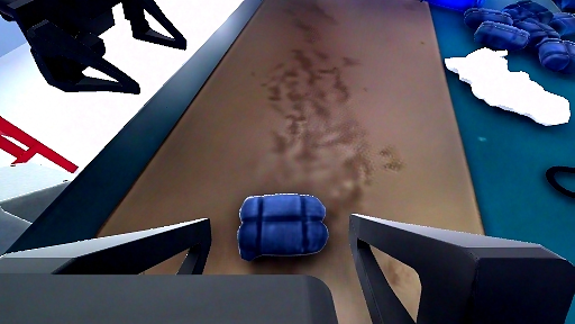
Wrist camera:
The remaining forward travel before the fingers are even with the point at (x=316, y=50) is 7 inches.
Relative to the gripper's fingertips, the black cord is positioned 7 inches to the right, 0 inches up and 2 inches forward.
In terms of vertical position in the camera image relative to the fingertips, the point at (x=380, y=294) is further down.
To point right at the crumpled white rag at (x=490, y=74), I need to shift 7 inches to the right and 3 inches up.
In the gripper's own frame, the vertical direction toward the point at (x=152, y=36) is up.
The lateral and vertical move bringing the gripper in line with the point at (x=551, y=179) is 7 inches to the right and 0 inches up.
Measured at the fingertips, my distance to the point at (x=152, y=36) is 12 inches.
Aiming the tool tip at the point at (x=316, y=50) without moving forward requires 1 inch to the right and 5 inches up.
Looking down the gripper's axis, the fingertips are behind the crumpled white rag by 5 inches.
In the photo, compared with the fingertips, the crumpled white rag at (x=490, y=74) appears higher.
